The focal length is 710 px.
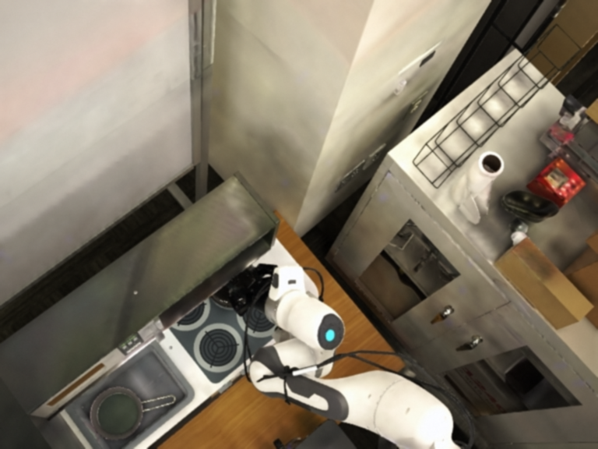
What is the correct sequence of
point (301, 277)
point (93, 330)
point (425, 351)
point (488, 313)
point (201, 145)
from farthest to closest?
point (425, 351) → point (201, 145) → point (488, 313) → point (301, 277) → point (93, 330)

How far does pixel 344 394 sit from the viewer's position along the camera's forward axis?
1.271m

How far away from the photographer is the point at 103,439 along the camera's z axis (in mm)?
1687

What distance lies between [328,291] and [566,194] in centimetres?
92.7

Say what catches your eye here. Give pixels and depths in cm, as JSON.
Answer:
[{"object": "carton", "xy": [558, 300], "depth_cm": 151.5}, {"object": "pan", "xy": [109, 411], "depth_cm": 171.4}, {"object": "cabinet door", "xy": [534, 376], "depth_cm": 185.0}, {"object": "white cylinder", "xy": [486, 168], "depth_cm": 150.0}]

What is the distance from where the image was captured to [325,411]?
4.229ft

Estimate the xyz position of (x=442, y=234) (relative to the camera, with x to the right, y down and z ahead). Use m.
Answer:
(0.351, 0.024, 1.727)

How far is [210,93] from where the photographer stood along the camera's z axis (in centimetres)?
171.2

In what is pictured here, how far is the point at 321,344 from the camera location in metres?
1.377

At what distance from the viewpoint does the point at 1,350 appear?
4.307ft

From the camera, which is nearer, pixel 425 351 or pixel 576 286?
pixel 576 286

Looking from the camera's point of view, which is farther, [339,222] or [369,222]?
[339,222]

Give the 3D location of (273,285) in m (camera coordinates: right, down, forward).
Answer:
(-0.053, 0.128, 1.480)

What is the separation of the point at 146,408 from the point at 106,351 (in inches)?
17.61

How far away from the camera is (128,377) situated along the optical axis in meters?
1.744

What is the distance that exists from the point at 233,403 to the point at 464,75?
1449 mm

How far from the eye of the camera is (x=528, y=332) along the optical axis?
1703mm

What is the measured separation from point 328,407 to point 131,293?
435 mm
